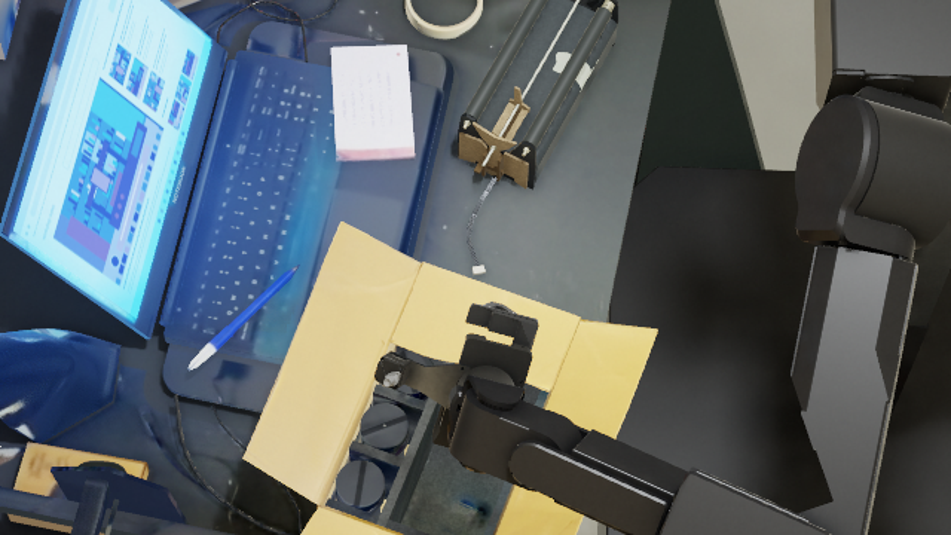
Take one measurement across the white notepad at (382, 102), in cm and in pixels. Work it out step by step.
Physical size: about 8.4 cm
Edges: (334, 105), (411, 101)
Apparent size = sqrt((411 - 334)^2 + (105 - 101)^2) = 77 px
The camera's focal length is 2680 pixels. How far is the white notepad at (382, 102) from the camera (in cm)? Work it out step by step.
Distance from the camera = focal length * physical size / apparent size = 2680 * 8.4 / 77 = 292.4 cm
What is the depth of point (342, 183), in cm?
288.8
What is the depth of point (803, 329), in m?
2.390
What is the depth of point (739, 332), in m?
3.414
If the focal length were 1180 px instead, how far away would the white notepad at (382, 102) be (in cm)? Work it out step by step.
Distance from the camera = focal length * physical size / apparent size = 1180 * 8.4 / 77 = 128.7 cm
